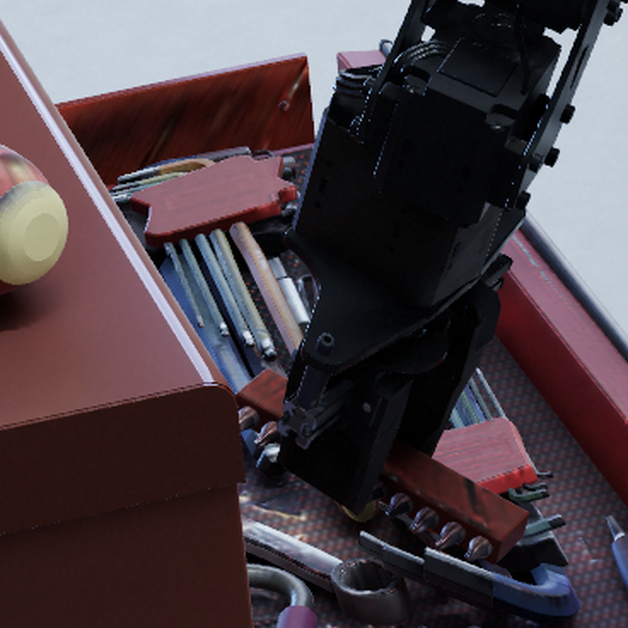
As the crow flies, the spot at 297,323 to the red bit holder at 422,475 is twenty-six centimetres.
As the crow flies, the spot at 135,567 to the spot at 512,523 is eighteen centimetres.
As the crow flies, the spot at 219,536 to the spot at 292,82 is fifty-eight centimetres.
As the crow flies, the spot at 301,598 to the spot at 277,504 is seven centimetres.
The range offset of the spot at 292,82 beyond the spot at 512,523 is forty-one centimetres.
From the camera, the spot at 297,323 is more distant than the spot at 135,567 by forty-two centimetres.
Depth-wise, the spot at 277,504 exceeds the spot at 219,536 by thirty-five centimetres.
